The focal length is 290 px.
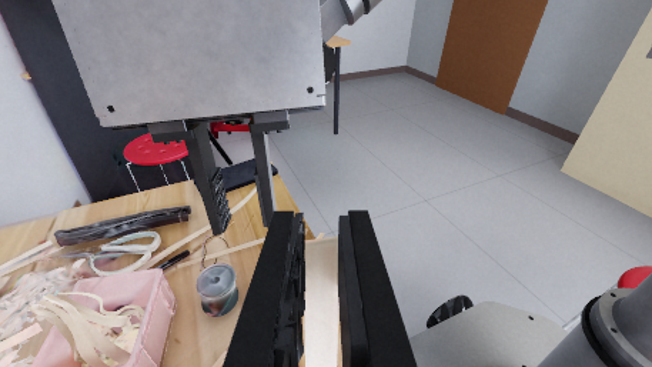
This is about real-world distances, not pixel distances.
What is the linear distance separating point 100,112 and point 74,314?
203mm

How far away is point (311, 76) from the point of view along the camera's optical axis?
7.29 inches

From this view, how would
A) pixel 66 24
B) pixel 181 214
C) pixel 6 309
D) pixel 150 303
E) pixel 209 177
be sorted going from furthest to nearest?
pixel 181 214 > pixel 6 309 > pixel 150 303 > pixel 209 177 > pixel 66 24

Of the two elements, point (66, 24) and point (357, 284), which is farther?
point (66, 24)

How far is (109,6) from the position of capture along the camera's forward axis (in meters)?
0.157

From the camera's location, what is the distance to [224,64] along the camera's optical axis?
0.578 ft

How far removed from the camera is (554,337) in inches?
30.30

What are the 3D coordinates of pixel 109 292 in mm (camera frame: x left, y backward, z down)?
(254, -343, 127)

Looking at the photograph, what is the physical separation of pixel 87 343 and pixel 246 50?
0.299 m

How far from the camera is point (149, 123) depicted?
18.8 centimetres

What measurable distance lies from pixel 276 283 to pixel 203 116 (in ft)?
0.496

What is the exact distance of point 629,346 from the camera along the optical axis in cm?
35.3

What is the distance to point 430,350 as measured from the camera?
74.1 cm

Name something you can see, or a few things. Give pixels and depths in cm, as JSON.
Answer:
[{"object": "white scissors", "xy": [146, 252], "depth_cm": 42.6}]

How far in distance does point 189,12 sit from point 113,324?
0.300 m

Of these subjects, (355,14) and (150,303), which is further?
(355,14)

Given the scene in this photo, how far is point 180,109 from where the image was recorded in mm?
183

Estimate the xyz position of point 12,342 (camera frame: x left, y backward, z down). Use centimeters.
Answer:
(32.8, -30.5, 16.6)
